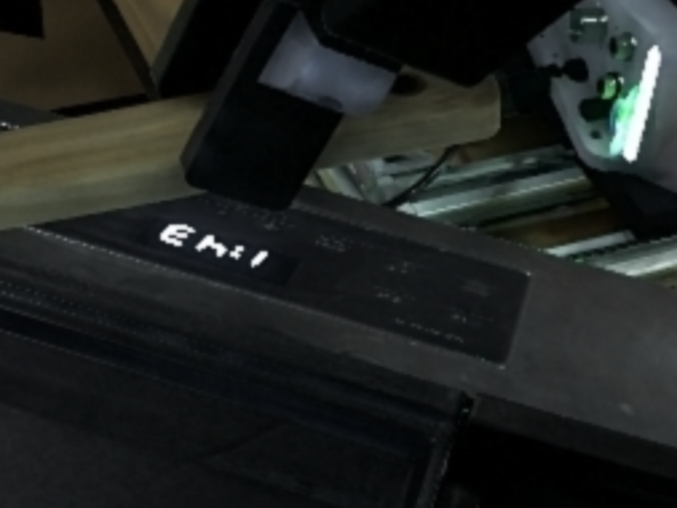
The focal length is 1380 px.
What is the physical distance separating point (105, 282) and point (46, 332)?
1.72 inches

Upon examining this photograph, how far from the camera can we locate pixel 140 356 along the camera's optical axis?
482 millimetres

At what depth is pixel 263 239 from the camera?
57.6 cm

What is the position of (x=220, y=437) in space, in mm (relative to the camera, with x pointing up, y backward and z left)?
(-62, -464, 40)

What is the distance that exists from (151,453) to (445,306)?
6.02 inches

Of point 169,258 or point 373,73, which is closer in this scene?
point 373,73

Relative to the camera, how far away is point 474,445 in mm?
475

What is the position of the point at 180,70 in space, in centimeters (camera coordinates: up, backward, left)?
(3.5, -26.2, 3.0)

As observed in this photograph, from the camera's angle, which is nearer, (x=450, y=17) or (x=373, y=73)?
(x=450, y=17)

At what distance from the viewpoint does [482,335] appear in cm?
54.0

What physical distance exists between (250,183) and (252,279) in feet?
0.995

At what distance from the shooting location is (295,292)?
54.3 cm

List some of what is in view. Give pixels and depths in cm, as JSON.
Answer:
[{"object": "wooden spatula", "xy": [49, 167], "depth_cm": 24.8}]

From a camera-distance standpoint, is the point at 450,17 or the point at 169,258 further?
the point at 169,258

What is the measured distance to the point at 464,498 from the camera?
0.474 m

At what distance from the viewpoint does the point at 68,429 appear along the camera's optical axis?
456 millimetres

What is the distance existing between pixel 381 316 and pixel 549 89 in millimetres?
403

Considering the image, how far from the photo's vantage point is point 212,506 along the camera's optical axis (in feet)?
1.443
